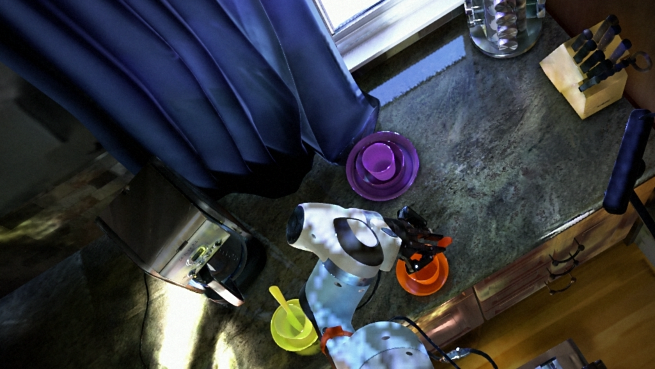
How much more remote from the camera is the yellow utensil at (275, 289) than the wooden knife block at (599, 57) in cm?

How much farther the yellow utensil at (275, 289) is than the wooden knife block at (599, 57) from the camera: 19 centimeters.

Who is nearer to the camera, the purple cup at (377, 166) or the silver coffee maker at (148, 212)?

When the purple cup at (377, 166) and the silver coffee maker at (148, 212) are compared by distance to the camera, the closer is the silver coffee maker.

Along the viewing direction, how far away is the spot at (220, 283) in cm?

The depth of the spot at (220, 283) is 147 centimeters.

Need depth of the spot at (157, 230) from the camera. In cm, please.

The spot at (157, 230) has a depth from the camera of 135 centimeters.

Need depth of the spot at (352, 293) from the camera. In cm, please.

The depth of the spot at (352, 293) is 107 centimeters.

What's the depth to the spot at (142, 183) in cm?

The distance between the lens and the spot at (142, 183) is 139 centimeters.

